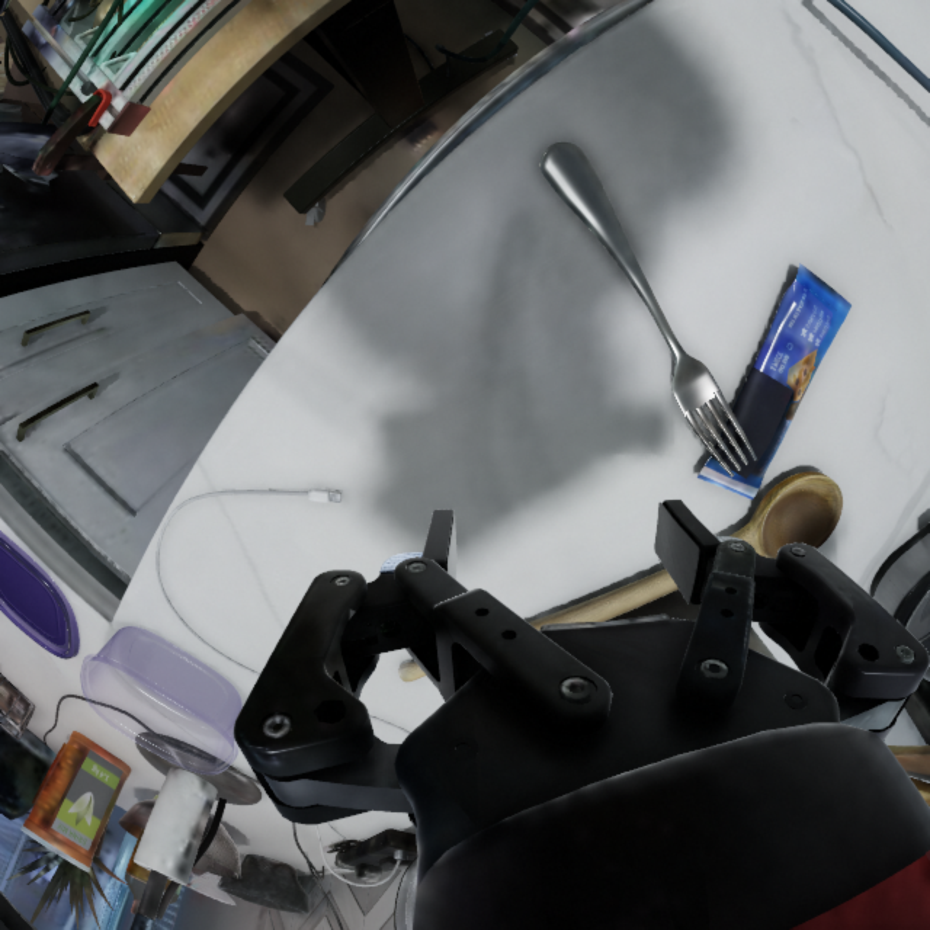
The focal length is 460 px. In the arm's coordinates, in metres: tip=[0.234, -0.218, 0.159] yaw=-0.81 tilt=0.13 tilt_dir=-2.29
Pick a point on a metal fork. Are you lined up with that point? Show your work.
Metal fork: at (693, 388)
Going straight down, the gripper lands at: (531, 432)
Error right in the image ≈ 0.089 m
Error up in the image ≈ 0.025 m
Image right, in the arm's axes = (cos(yaw), sin(yaw)) = (cos(-0.81), sin(-0.81)) = (0.689, -0.724)
Image up, in the arm's axes = (-sin(yaw), cos(yaw)) = (0.724, 0.689)
Move = error right × image right + error up × image up = 0.089 × (0.689, -0.724) + 0.025 × (0.724, 0.689) = (0.079, -0.047) m
New position = tip + move = (0.234, -0.218) + (0.079, -0.047) = (0.313, -0.265) m
Length of the move = √(0.079² + (-0.047)²) = 0.092 m
Lined up (within 0.02 m)? 0.092 ≥ 0.02, so no
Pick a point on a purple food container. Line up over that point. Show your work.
Purple food container: at (150, 676)
Going straight down, the gripper lands at: (531, 432)
Error right in the image ≈ -0.303 m
Error up in the image ≈ -0.179 m
Image right, in the arm's axes = (cos(yaw), sin(yaw)) = (cos(-0.81), sin(-0.81)) = (0.689, -0.724)
Image up, in the arm's axes = (-sin(yaw), cos(yaw)) = (0.724, 0.689)
Move = error right × image right + error up × image up = -0.303 × (0.689, -0.724) + (-0.179) × (0.724, 0.689) = (-0.338, 0.096) m
New position = tip + move = (0.234, -0.218) + (-0.338, 0.096) = (-0.104, -0.122) m
Length of the move = √((-0.338)² + 0.096²) = 0.351 m
Lined up already (within 0.02 m)? 0.351 ≥ 0.02, so no
